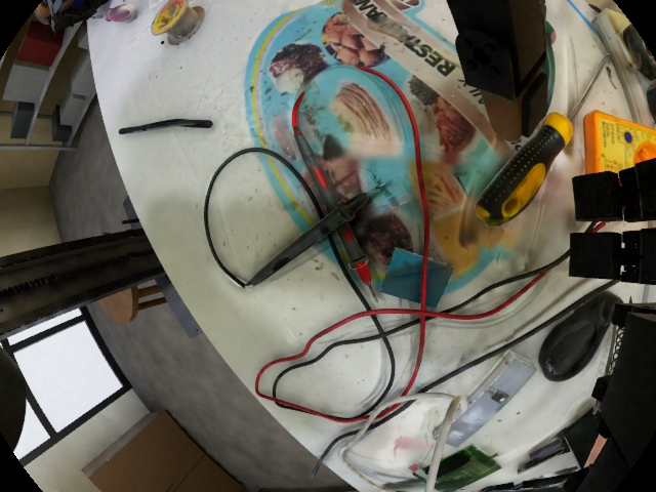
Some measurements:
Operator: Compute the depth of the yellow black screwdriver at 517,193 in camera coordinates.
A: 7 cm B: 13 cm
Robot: B
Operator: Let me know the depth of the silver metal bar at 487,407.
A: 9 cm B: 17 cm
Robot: B
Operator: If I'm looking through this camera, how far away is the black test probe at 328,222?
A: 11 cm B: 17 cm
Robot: B
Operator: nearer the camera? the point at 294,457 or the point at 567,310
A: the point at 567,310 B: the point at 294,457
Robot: A
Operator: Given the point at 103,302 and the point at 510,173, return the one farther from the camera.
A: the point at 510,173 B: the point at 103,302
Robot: B
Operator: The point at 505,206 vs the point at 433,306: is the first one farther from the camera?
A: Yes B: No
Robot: B
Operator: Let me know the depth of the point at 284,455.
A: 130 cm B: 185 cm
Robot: A
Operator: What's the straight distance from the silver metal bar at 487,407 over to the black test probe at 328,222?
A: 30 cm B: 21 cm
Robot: B
